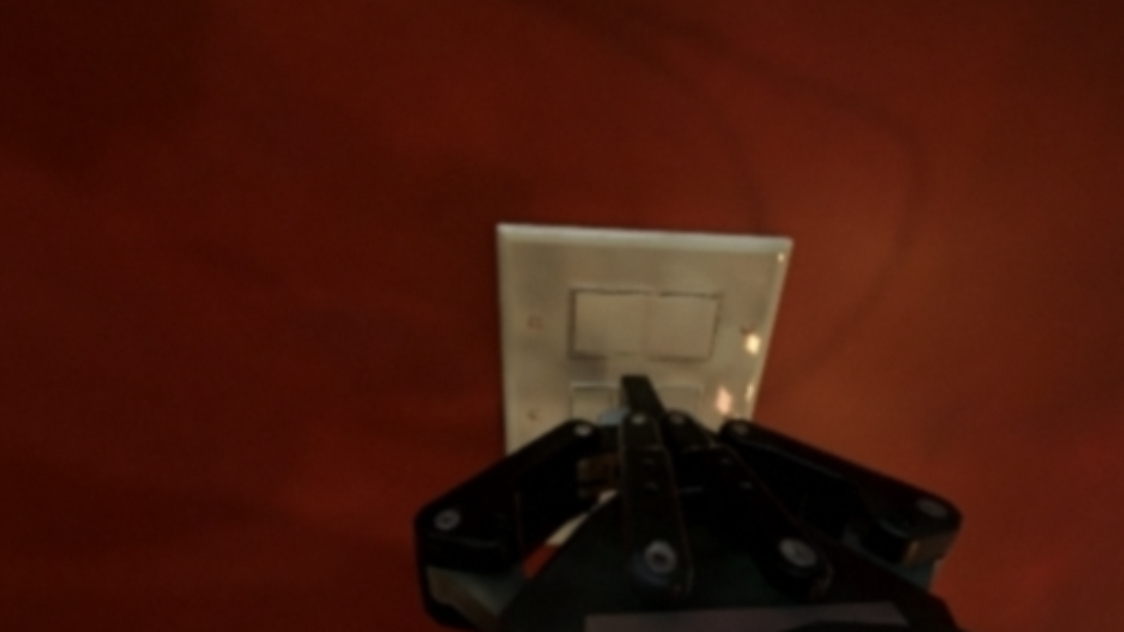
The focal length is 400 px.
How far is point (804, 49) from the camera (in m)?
0.148
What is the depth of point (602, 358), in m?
0.182
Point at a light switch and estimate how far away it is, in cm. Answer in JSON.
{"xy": [680, 317], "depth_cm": 17.4}
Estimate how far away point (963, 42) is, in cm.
15.1
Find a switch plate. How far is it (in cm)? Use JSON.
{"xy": [545, 362], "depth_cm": 18.2}
